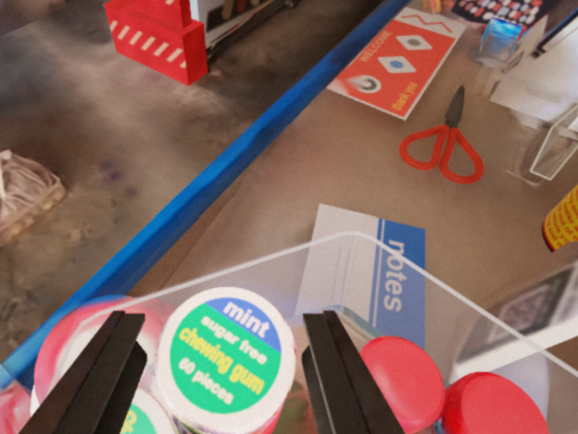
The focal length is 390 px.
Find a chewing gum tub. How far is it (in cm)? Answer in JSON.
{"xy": [223, 335], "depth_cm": 14.6}
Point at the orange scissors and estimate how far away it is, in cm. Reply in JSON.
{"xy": [455, 107], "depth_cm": 64.2}
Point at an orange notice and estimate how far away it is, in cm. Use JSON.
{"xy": [404, 40], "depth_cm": 79.2}
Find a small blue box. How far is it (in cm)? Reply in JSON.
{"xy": [496, 34], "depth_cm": 73.4}
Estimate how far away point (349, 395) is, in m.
0.102
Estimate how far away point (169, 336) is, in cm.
14.6
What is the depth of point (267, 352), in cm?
14.3
